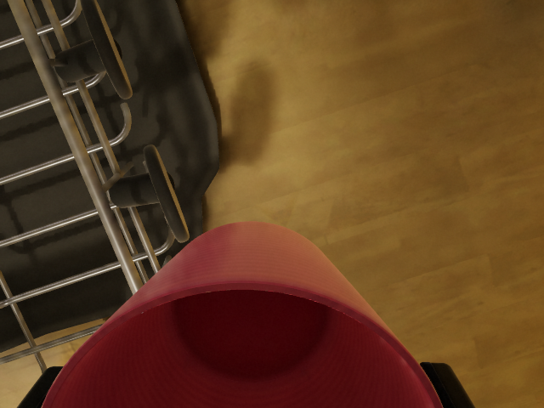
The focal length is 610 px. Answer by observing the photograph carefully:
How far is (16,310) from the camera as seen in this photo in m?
0.33

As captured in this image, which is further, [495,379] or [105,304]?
[495,379]

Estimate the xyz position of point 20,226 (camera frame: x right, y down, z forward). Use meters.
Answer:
(-0.146, 0.013, 0.352)

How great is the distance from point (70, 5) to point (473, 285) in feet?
0.94

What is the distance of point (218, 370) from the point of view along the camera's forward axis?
0.19 m

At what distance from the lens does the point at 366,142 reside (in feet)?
1.18

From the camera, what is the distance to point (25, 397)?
0.379ft

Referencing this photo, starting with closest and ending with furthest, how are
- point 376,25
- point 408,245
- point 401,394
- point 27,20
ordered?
point 401,394
point 27,20
point 376,25
point 408,245

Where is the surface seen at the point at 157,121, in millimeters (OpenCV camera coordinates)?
(-64, -46, 340)

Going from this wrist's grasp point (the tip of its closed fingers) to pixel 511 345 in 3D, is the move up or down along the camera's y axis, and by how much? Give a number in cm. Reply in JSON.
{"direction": "down", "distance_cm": 4.9}

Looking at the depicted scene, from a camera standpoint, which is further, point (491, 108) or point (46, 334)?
point (46, 334)

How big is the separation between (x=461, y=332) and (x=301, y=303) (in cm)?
23.5

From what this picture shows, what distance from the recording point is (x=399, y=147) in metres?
0.36

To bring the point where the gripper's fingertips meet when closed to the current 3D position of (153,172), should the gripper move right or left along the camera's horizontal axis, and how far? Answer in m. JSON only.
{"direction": "left", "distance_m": 0.038}

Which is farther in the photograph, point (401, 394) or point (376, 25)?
point (376, 25)

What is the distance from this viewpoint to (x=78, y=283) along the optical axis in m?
0.36

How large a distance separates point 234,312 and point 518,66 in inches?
9.85

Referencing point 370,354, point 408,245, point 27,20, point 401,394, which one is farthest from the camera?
point 408,245

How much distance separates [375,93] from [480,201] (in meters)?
0.09

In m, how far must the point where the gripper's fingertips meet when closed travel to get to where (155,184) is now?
0.10

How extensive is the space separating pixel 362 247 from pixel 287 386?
19.4 centimetres

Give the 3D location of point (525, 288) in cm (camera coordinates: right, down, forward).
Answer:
(16.0, 5.4, 38.3)

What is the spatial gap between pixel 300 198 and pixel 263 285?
0.876ft

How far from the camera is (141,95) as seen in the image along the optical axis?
1.105 ft

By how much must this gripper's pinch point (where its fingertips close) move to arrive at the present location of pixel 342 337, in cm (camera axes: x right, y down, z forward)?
(2.6, -0.3, 3.9)

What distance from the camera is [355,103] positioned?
1.160 ft

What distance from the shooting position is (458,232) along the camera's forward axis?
1.225 feet
